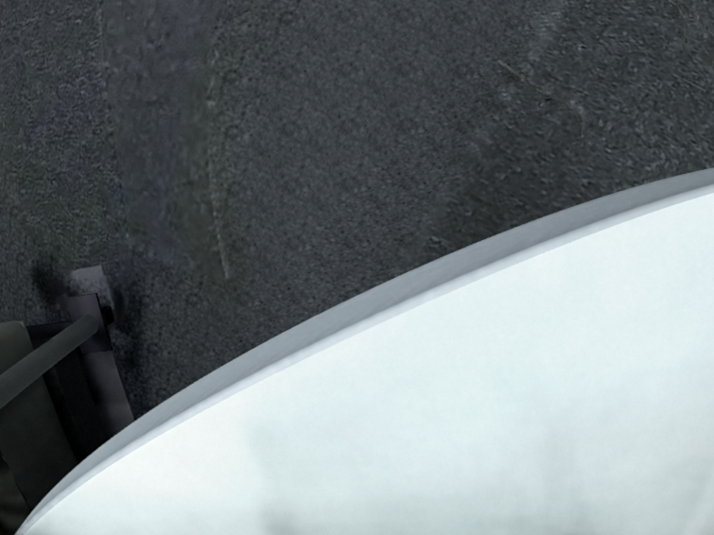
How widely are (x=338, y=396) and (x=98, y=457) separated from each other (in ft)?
0.283

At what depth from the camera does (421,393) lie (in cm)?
11.2

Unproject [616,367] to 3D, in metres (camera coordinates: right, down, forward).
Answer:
(0.071, 0.027, 0.112)

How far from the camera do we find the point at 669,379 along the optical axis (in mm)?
114

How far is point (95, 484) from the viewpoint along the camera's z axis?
0.119m

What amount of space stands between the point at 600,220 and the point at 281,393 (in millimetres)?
90

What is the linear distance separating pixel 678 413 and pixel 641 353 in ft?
0.102

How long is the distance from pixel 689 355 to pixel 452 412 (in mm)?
75

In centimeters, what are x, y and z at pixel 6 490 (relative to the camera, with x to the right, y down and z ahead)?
(-83.4, 51.3, 79.3)

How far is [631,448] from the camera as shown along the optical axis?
11.9cm

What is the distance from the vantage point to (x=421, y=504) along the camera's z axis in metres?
0.121

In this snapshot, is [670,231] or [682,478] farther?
[682,478]

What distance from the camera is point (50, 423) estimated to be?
718 mm

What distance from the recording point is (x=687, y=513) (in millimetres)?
129

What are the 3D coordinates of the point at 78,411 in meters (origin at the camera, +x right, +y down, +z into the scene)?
(-0.549, 0.277, 0.776)

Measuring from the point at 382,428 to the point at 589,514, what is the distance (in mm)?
81

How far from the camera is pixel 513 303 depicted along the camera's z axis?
10.7cm

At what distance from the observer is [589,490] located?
0.402 ft

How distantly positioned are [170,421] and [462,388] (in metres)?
0.078
